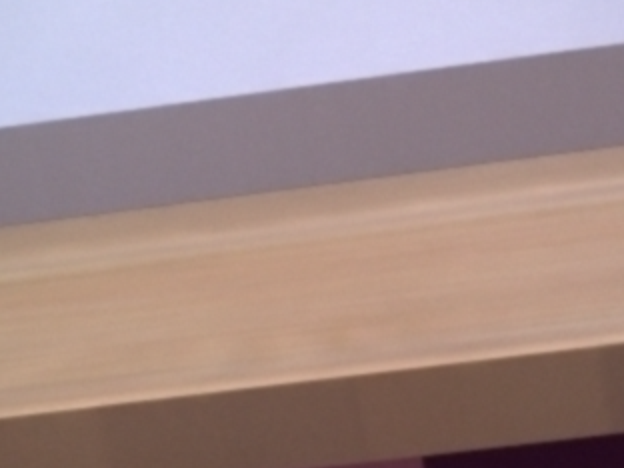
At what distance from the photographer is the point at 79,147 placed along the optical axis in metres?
0.517

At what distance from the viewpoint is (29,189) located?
1.712 feet

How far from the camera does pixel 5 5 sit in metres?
0.616

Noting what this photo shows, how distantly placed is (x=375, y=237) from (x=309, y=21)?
8.8cm

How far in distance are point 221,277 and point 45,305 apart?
34 millimetres

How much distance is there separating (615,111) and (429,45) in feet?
0.141

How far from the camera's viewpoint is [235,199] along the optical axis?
518 mm

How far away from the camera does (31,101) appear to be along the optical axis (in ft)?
1.744

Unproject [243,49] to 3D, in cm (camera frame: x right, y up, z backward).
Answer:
(-1.5, 4.0, -54.2)

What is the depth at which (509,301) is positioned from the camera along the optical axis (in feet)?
1.448

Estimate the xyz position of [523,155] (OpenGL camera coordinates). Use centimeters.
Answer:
(4.3, 1.6, -51.0)

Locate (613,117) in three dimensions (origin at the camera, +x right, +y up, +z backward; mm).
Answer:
(61, 24, -506)

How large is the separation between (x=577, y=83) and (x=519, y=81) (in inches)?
0.46

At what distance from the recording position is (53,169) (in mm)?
520

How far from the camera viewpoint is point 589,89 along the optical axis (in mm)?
504

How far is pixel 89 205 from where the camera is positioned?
0.522 m
